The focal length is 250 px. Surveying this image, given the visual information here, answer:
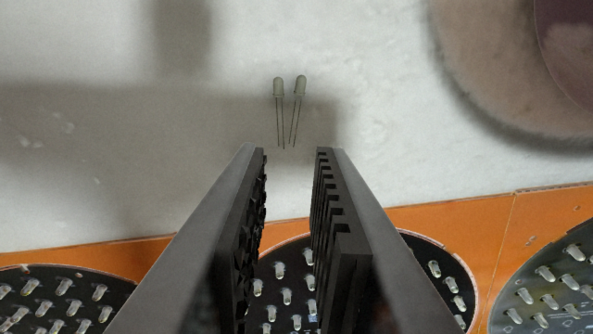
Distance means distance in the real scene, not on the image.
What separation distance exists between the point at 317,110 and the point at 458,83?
0.067 metres

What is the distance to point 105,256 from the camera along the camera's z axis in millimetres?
156

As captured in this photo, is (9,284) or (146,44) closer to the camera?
(146,44)

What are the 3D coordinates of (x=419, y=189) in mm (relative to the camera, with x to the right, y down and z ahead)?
(69, 13, 143)

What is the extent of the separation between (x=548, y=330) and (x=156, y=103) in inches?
12.35

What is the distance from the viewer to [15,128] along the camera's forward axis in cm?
12.5

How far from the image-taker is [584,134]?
130 mm

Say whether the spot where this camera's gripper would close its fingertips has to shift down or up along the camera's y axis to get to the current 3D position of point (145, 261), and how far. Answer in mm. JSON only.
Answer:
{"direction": "down", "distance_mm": 54}

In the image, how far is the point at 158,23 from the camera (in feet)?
0.351

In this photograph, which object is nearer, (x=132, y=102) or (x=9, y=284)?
(x=132, y=102)

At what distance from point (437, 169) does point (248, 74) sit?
0.110 m

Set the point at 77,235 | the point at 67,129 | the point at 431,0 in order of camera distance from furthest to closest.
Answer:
the point at 77,235 > the point at 67,129 > the point at 431,0

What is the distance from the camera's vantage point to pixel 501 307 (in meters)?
0.183

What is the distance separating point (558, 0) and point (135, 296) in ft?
0.465

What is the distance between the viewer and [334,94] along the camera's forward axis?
12.0 cm

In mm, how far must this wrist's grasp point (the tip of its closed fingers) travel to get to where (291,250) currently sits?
98

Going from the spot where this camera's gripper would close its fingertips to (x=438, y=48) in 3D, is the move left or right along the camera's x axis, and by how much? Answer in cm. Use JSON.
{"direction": "right", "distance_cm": 6.5}

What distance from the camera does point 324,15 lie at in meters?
0.106

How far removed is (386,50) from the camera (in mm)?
112

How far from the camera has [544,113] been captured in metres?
0.126

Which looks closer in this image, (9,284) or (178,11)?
(178,11)

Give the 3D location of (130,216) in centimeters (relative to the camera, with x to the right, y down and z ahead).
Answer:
(-9.7, 2.9, 14.8)

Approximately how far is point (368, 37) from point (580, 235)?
0.586ft

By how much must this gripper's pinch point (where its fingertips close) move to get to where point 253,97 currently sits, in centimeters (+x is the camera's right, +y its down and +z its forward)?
(-1.9, -3.8, 5.0)

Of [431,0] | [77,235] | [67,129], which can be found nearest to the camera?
[431,0]

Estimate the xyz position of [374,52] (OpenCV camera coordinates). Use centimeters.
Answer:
(3.5, -5.1, 11.2)

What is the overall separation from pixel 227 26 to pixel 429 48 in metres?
0.089
